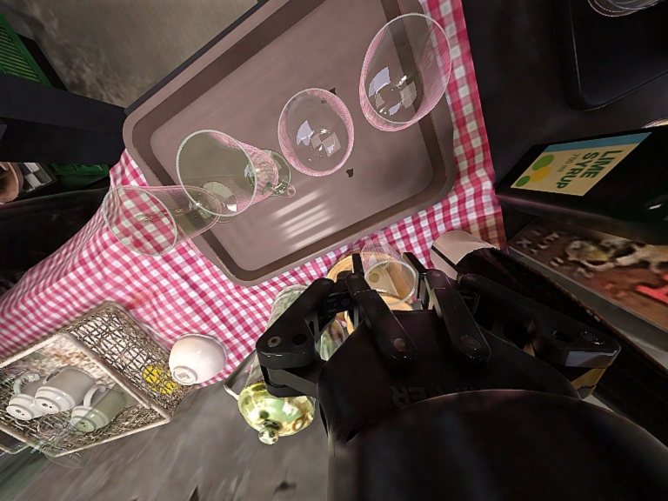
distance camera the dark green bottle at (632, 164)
167 mm
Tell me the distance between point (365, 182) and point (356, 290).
237 mm
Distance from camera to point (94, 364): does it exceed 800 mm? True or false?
false
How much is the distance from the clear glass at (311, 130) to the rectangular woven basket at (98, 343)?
507 mm
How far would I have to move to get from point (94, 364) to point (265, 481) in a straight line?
502 mm
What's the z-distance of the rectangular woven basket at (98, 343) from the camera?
344 mm
